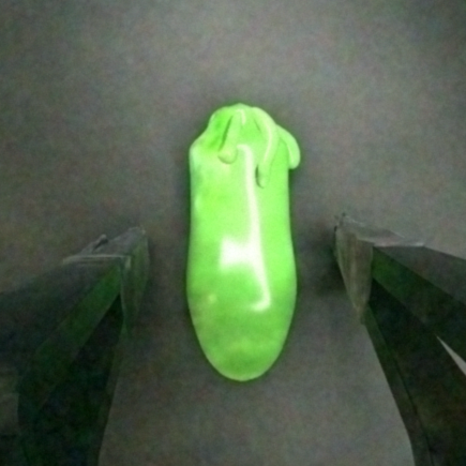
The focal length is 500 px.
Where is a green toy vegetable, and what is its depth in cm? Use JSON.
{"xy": [237, 294], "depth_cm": 13.0}
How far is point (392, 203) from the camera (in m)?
0.162
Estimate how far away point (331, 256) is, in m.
0.162
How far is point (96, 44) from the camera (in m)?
0.161
